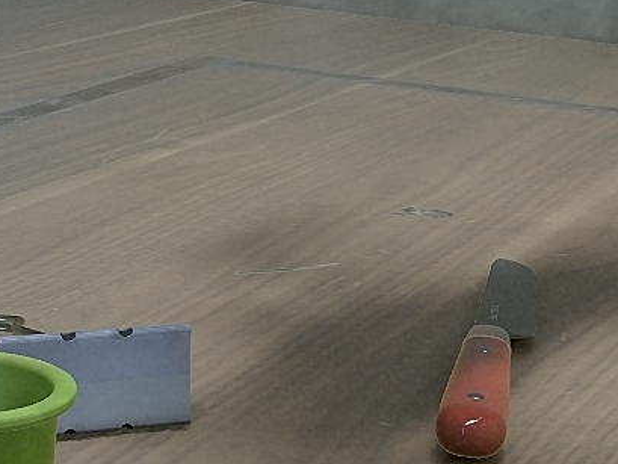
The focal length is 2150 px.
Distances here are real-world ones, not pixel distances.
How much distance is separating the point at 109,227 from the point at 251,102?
0.876 feet

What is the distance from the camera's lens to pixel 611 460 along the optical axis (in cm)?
54.5

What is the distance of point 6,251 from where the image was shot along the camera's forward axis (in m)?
0.717

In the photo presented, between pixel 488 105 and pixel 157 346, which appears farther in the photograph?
pixel 488 105

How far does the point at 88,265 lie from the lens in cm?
70.6

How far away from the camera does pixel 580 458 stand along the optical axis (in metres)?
0.545

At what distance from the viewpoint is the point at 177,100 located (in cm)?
100.7

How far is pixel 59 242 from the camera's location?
2.405 feet

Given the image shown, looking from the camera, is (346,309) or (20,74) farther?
(20,74)

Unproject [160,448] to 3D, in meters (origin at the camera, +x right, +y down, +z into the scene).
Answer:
(-0.037, 0.054, 0.536)

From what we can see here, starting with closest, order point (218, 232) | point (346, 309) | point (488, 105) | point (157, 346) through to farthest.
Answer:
point (157, 346)
point (346, 309)
point (218, 232)
point (488, 105)

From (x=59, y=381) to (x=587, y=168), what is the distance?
0.475 metres

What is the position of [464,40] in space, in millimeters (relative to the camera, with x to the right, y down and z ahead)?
(90, -111, 1252)

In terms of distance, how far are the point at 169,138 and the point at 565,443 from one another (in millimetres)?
396

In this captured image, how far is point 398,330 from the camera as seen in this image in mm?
651

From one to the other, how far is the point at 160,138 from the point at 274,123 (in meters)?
0.068

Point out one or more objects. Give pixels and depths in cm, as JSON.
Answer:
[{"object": "knife", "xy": [484, 392], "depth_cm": 54.9}]

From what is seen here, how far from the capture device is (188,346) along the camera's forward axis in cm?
54.8
